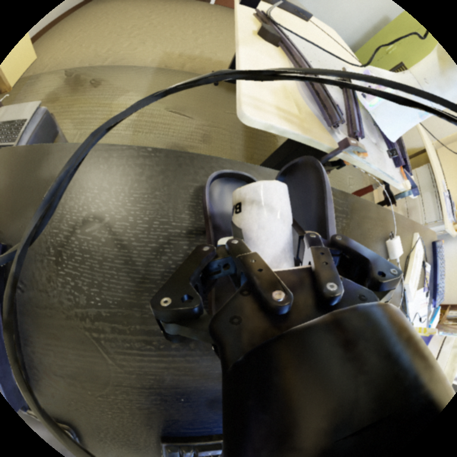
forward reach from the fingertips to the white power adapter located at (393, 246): 102 mm.
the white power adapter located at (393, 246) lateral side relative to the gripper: Right.
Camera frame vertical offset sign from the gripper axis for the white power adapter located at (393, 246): Down.
